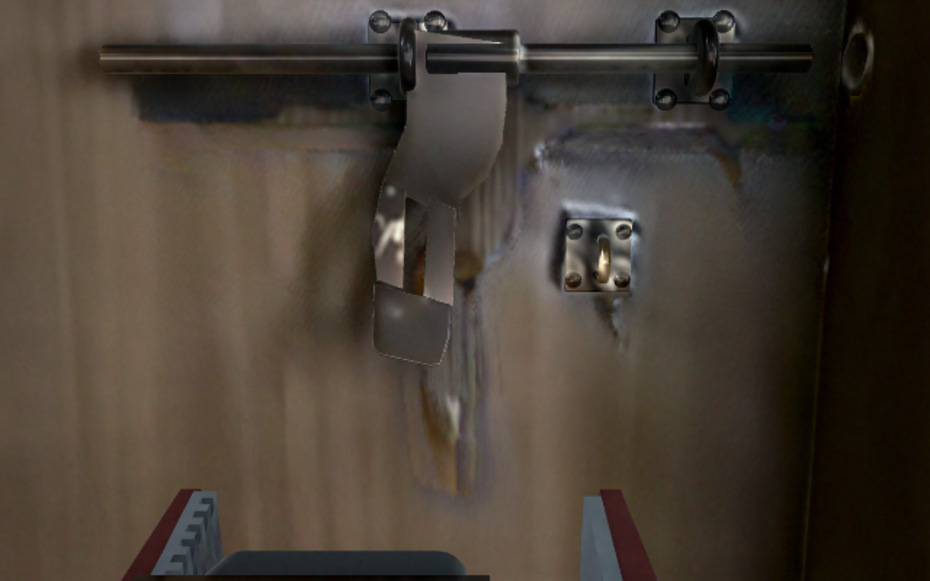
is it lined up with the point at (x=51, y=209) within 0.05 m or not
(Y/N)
N
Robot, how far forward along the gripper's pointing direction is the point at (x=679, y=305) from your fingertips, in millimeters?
122 mm
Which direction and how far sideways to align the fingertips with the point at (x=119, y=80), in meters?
Left 0.091 m
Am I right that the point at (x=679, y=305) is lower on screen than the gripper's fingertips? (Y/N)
N
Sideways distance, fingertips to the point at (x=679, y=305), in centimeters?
Right 7.9 cm
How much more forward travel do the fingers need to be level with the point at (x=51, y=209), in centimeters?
12.7 cm
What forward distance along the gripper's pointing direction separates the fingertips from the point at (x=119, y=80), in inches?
5.3 in
